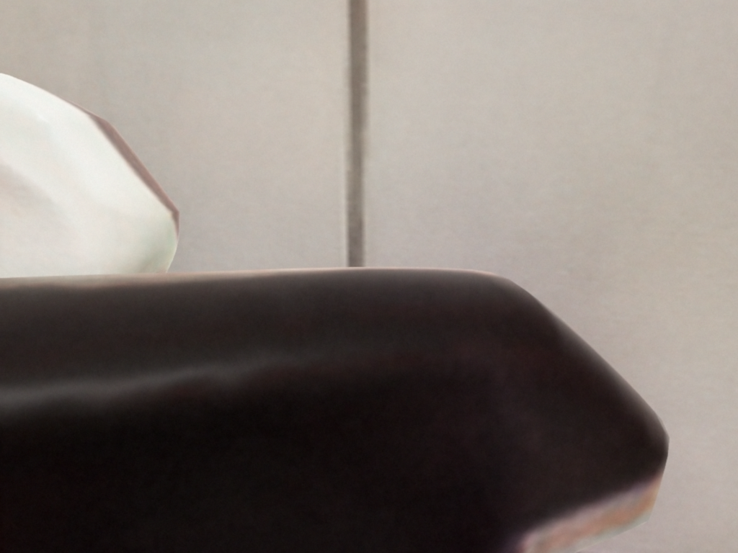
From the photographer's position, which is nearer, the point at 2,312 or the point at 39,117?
the point at 2,312

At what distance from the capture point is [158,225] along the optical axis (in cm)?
11.5

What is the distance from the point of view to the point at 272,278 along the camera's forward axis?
0.209 feet

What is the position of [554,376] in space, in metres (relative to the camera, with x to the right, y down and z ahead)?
(0.017, 0.009, 0.060)

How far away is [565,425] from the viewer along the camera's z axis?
2.43 inches

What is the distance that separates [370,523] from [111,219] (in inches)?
2.88

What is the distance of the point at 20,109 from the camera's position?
0.108 meters

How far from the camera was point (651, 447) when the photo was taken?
6.7 cm

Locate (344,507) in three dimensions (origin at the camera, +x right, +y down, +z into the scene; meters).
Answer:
(-0.002, 0.021, 0.059)

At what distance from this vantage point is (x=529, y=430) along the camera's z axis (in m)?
0.061

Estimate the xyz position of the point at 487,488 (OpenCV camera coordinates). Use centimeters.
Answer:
(1.1, 2.0, 6.2)

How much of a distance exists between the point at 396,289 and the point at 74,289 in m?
0.030

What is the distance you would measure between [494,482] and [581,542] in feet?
0.051

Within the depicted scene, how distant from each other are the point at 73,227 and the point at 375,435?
0.251 feet

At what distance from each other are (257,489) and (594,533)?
38 millimetres

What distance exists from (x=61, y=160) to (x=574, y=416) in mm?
91

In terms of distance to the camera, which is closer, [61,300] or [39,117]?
[61,300]

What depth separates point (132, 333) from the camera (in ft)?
0.175

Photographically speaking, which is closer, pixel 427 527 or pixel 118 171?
pixel 427 527

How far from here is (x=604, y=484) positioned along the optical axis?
0.218 ft

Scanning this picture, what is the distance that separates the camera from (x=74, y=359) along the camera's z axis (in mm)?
50
